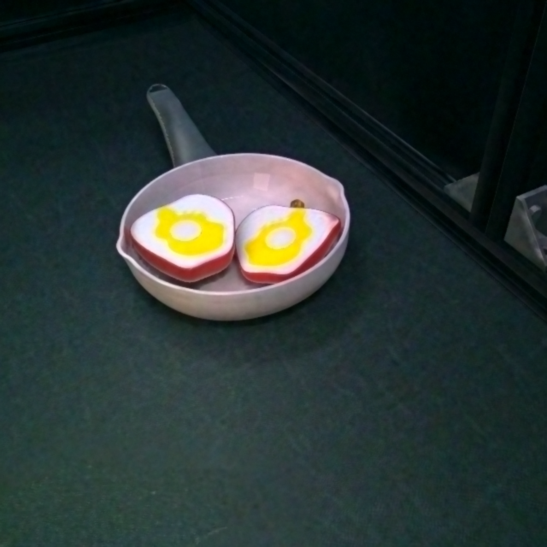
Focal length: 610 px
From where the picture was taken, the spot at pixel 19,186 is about 0.394 meters away.
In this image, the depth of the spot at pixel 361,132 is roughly 0.390 meters.
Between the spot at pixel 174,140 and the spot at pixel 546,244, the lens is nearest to the spot at pixel 546,244.
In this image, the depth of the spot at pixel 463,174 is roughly 0.355 meters.
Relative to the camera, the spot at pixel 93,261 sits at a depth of 0.339 meters.
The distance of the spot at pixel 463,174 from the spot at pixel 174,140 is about 0.172 meters.
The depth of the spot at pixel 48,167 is 0.408 meters.
